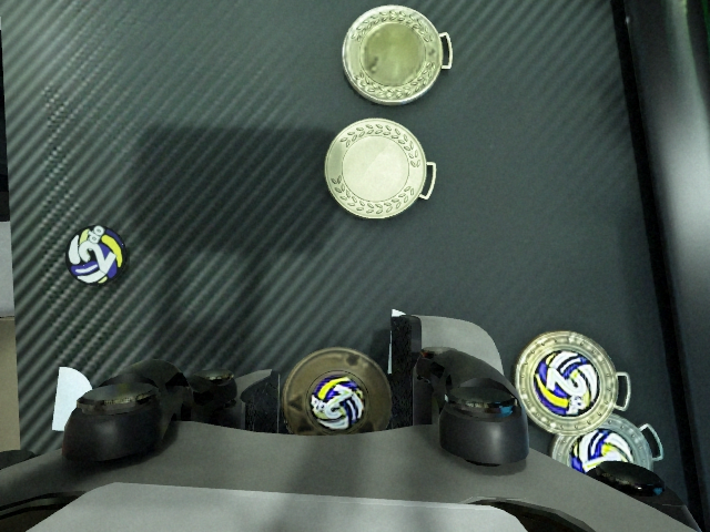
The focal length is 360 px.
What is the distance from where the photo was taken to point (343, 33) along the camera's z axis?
135 millimetres

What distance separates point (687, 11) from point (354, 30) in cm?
11.5

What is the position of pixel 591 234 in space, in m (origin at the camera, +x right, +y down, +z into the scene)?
(0.087, -0.012, 0.132)

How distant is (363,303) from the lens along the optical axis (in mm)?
131

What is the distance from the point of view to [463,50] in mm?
135

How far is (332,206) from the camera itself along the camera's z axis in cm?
13.2

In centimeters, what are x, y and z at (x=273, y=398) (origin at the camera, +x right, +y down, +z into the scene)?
(-2.3, 3.8, 10.4)

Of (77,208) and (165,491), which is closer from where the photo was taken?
(165,491)

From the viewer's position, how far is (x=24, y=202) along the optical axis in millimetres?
132

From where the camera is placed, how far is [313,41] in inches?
5.33

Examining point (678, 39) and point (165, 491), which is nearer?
point (165, 491)

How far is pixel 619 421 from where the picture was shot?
0.416 ft

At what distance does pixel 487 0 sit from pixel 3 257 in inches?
29.75

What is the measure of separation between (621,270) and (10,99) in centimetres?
23.4

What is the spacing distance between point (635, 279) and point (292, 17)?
159 mm

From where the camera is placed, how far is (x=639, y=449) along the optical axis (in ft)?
0.414

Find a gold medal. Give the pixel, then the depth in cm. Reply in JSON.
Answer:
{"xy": [377, 162], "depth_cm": 13.1}

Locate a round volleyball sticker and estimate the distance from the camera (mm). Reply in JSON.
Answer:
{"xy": [85, 262], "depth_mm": 129}
